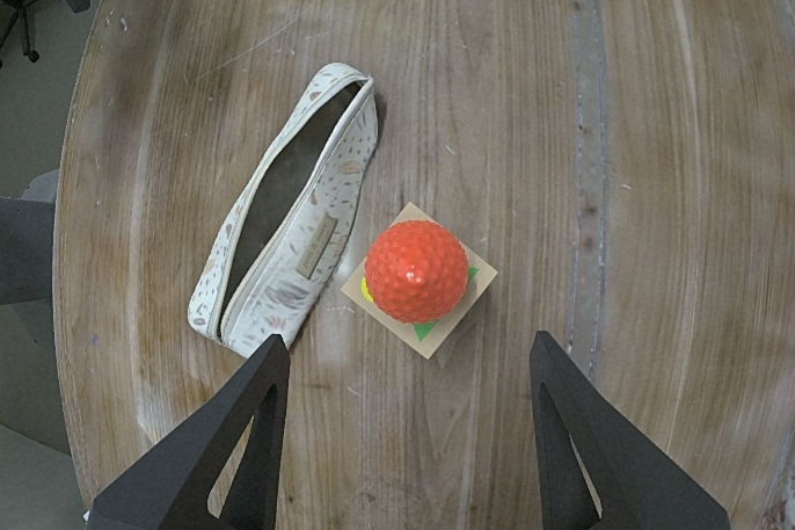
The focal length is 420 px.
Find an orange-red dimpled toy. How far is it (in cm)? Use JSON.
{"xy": [410, 281], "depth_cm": 12.9}
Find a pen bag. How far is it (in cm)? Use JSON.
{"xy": [325, 182], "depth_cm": 24.5}
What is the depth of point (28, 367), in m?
1.18
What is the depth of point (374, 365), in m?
0.29
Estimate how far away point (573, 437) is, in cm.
8.9
